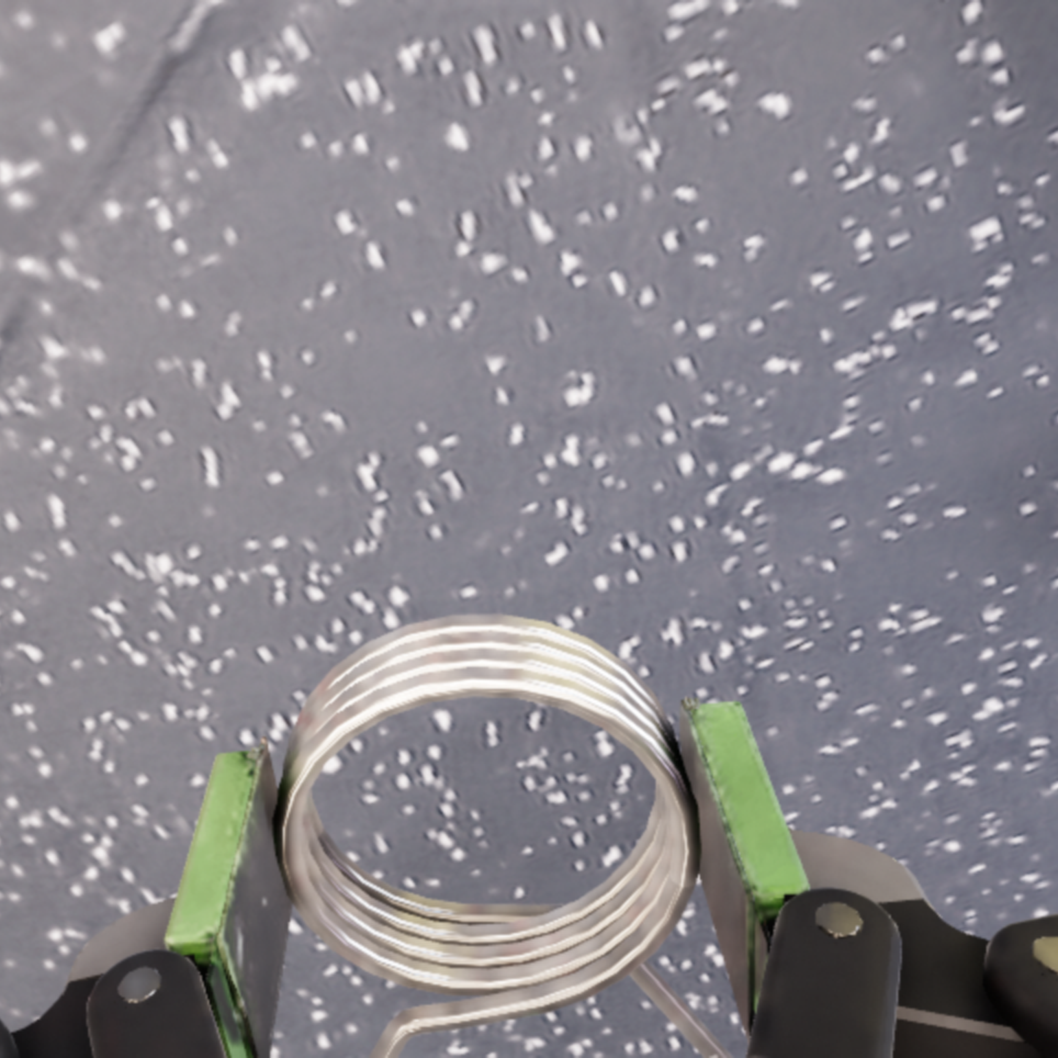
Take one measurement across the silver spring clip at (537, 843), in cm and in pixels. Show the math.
Actual span ≈ 5.7 cm
Endpoints: (283, 878), (699, 821)
Span in pixels = sqrt((699 - 283)^2 + (878 - 821)^2) = 420 px
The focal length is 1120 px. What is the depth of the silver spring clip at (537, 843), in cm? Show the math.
Depth = focal length * actual span / span in pixels = 1120 * 5.7 / 420 = 15.2 cm
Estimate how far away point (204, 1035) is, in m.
0.109
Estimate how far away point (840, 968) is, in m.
0.107
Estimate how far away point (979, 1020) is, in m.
0.105
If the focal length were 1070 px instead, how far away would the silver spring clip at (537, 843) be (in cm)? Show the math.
Depth = focal length * actual span / span in pixels = 1070 * 5.7 / 420 = 14.5 cm
